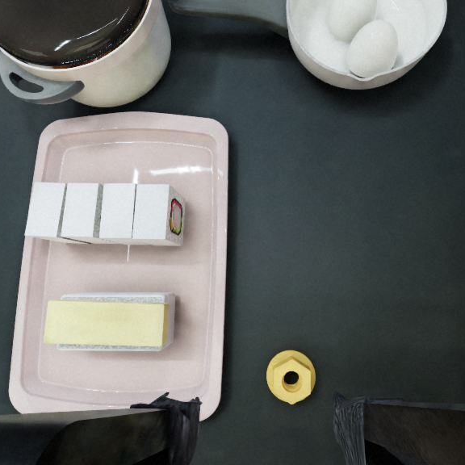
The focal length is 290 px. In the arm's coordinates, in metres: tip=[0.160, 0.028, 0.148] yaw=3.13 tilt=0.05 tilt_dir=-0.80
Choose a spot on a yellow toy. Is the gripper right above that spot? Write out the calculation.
Yellow toy: at (282, 366)
Spot straight below the gripper: (268, 344)
Error right in the image: about 0.010 m
Error up in the image: about -0.011 m
Image right, in the arm's axes = (cos(yaw), sin(yaw)) = (cos(3.13), sin(3.13)) = (-1.000, 0.012)
Image up, in the arm's axes = (-sin(yaw), cos(yaw)) = (-0.012, -1.000)
Move = error right * image right + error up * image up = 0.010 * (-1.000, 0.012) + (-0.011) * (-0.012, -1.000) = (-0.010, 0.011) m
Target = tip + move = (0.160, 0.028) + (-0.010, 0.011) = (0.150, 0.039) m
Length of the move = sqrt((-0.010)^2 + 0.011^2) = 0.015 m
Lined up (within 0.02 m)? 0.015 < 0.02, so yes
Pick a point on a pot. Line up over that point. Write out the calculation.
Pot: at (132, 80)
Spot straight below the gripper: (268, 344)
Error right in the image: about -0.099 m
Error up in the image: about 0.190 m
Image right, in the arm's axes = (cos(yaw), sin(yaw)) = (cos(3.13), sin(3.13)) = (-1.000, 0.012)
Image up, in the arm's axes = (-sin(yaw), cos(yaw)) = (-0.012, -1.000)
Move = error right * image right + error up * image up = -0.099 * (-1.000, 0.012) + 0.190 * (-0.012, -1.000) = (0.097, -0.191) m
Target = tip + move = (0.160, 0.028) + (0.097, -0.191) = (0.257, -0.163) m
Length of the move = sqrt(0.097^2 + (-0.191)^2) = 0.214 m
Lined up to begin with (within 0.02 m)? 0.214 >= 0.02, so no
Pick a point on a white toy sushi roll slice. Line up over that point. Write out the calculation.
White toy sushi roll slice: at (157, 201)
Spot straight below the gripper: (268, 344)
Error right in the image: about -0.071 m
Error up in the image: about 0.096 m
Image right, in the arm's axes = (cos(yaw), sin(yaw)) = (cos(3.13), sin(3.13)) = (-1.000, 0.012)
Image up, in the arm's axes = (-sin(yaw), cos(yaw)) = (-0.012, -1.000)
Move = error right * image right + error up * image up = -0.071 * (-1.000, 0.012) + 0.096 * (-0.012, -1.000) = (0.070, -0.097) m
Target = tip + move = (0.160, 0.028) + (0.070, -0.097) = (0.230, -0.069) m
Length of the move = sqrt(0.070^2 + (-0.097)^2) = 0.120 m
Lined up to begin with (within 0.02 m)? 0.120 >= 0.02, so no
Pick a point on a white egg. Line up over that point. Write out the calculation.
White egg: at (368, 50)
Spot straight below the gripper: (268, 344)
Error right in the image: about 0.074 m
Error up in the image: about 0.211 m
Image right, in the arm's axes = (cos(yaw), sin(yaw)) = (cos(3.13), sin(3.13)) = (-1.000, 0.012)
Image up, in the arm's axes = (-sin(yaw), cos(yaw)) = (-0.012, -1.000)
Move = error right * image right + error up * image up = 0.074 * (-1.000, 0.012) + 0.211 * (-0.012, -1.000) = (-0.077, -0.210) m
Target = tip + move = (0.160, 0.028) + (-0.077, -0.210) = (0.083, -0.182) m
Length of the move = sqrt((-0.077)^2 + (-0.210)^2) = 0.224 m
Lined up to begin with (within 0.02 m)? 0.224 >= 0.02, so no
